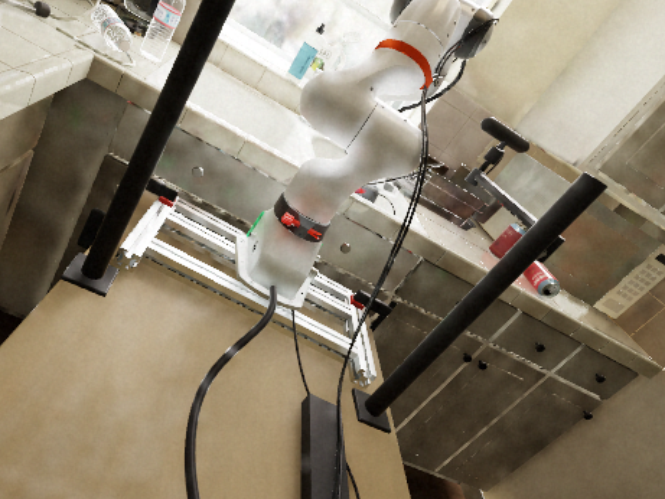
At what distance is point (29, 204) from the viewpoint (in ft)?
3.505

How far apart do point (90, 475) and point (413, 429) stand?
1.376 metres

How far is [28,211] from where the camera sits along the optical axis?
107.8 cm

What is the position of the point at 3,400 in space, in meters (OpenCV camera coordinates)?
(-0.360, 0.164, 0.456)

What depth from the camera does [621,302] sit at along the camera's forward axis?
5.700 ft

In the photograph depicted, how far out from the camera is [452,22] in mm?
828

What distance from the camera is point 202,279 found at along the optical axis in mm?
792

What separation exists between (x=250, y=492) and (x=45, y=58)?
2.602 feet

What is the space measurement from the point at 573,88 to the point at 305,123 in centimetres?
90.4

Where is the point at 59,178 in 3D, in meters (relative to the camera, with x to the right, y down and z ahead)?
(-0.693, -0.181, 1.044)

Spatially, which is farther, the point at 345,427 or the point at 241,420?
the point at 345,427

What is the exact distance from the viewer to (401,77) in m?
0.805

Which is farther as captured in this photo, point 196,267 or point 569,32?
point 569,32

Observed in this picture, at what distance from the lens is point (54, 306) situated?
585mm

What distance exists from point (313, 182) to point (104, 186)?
1.915 ft

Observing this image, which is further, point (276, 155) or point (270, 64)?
point (270, 64)

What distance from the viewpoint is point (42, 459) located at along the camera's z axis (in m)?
0.440
